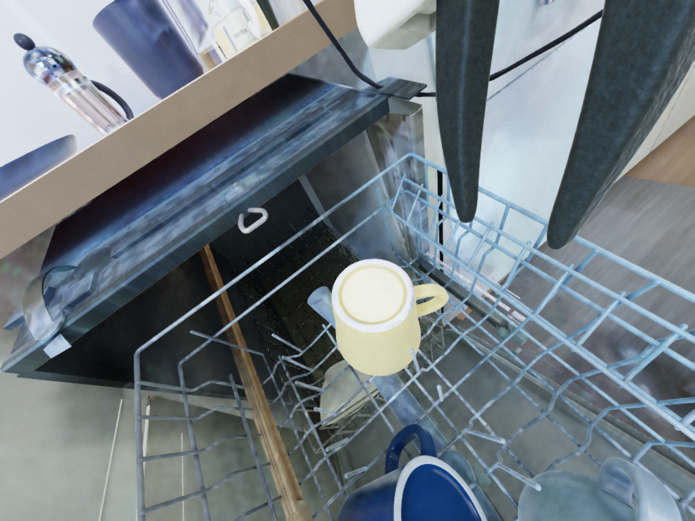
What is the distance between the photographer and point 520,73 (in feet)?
1.31

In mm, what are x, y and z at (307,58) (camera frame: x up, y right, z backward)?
(199, -39, -234)

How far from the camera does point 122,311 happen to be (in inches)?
11.43

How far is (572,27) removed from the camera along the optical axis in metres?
0.40

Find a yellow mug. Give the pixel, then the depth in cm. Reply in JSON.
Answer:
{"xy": [387, 290], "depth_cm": 22.9}

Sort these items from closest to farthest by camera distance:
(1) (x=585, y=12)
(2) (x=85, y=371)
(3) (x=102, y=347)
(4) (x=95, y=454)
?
(2) (x=85, y=371) < (3) (x=102, y=347) < (4) (x=95, y=454) < (1) (x=585, y=12)

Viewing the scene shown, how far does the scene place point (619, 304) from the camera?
0.17 meters

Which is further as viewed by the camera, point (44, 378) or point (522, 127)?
point (522, 127)

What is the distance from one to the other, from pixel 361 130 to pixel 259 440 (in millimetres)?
604

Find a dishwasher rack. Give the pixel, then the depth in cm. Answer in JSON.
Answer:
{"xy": [396, 395], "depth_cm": 27.3}

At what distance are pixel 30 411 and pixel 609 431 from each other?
67.4 centimetres

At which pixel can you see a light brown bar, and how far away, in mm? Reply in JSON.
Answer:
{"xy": [278, 458], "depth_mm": 268}

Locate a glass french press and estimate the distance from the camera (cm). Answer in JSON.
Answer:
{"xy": [64, 88], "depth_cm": 46.4}

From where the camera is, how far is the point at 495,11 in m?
0.10

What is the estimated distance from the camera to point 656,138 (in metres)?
0.85

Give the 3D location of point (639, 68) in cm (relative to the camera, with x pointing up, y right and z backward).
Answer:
(5.1, 7.8, -6.3)

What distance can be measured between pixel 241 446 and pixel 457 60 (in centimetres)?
60.7

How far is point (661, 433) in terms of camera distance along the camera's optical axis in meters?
0.55

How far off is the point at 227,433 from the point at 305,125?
1.733ft

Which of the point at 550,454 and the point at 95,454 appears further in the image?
the point at 550,454

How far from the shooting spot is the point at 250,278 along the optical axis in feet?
2.98
